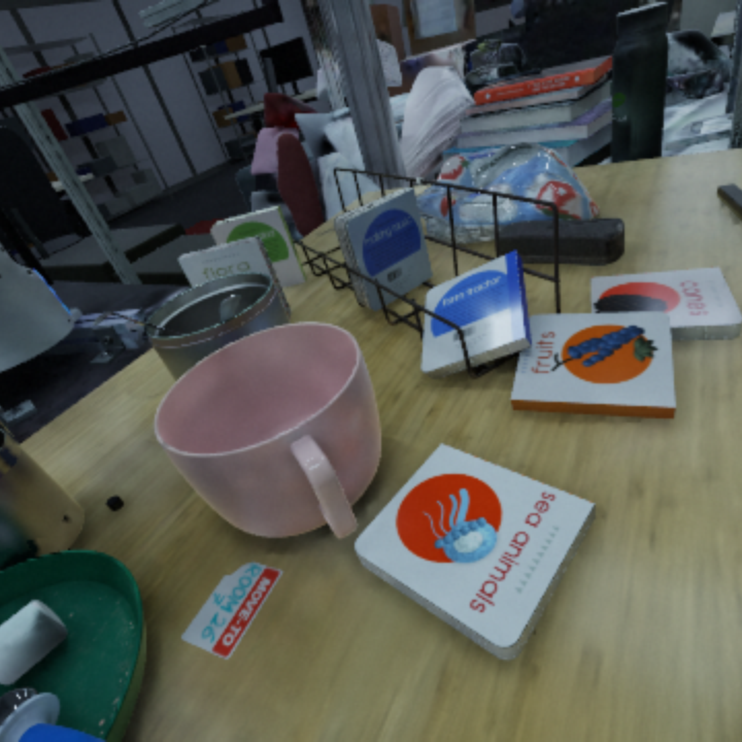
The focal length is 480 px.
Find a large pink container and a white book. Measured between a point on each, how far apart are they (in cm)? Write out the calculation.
Large pink container: at (246, 415), depth ≈ 35.4 cm
White book: at (493, 545), depth ≈ 24.4 cm
Offset in the image plane ≈ 17.0 cm
Depth offset = 35.4 − 24.4 = 11.0 cm
Straight-line distance = √(offset in the image plane² + depth offset²) = √(17.0² + 11.0²) = 20.2 cm
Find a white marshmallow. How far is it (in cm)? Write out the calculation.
Position in the image: (9, 658)
Edge pixels: (4, 624), (36, 663)
Apparent span = √((36 − 4)² + (663 − 624)²) = 50 px
Real span ≈ 2.7 cm
Depth = focal length × real span / apparent span = 480 × 2.7 / 50 = 25.9 cm
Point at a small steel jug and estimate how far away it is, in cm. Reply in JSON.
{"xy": [11, 524], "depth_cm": 30.3}
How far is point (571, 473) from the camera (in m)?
0.285
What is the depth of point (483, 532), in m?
0.252
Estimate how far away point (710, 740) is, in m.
0.175
